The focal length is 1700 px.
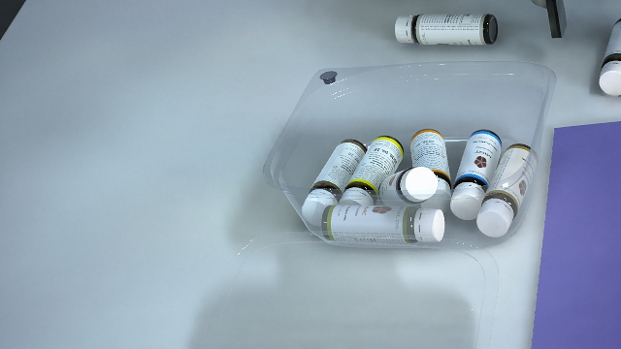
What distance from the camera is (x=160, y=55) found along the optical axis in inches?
55.94

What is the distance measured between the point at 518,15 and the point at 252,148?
24.9cm

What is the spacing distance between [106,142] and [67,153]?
31mm

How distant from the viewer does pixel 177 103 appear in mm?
1342

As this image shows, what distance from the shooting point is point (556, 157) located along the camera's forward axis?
1.15 m

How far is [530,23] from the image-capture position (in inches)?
52.28

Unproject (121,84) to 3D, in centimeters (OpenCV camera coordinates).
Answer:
(-15.4, -7.3, 139.1)

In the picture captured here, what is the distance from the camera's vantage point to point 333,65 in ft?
4.39

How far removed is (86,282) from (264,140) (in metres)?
0.19

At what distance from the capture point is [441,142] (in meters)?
1.16

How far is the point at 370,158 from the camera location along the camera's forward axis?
1156 mm

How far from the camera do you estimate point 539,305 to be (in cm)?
101.7

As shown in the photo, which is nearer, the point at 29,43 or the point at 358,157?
the point at 358,157

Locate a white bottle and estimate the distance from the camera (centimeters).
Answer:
(386,162), 115.6 centimeters

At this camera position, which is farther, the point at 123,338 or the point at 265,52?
the point at 265,52

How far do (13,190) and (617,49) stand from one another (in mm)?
458

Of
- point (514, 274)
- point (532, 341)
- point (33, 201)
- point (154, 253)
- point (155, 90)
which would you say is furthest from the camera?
point (155, 90)

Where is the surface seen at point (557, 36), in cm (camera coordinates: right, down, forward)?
(17.9, -10.0, 123.6)
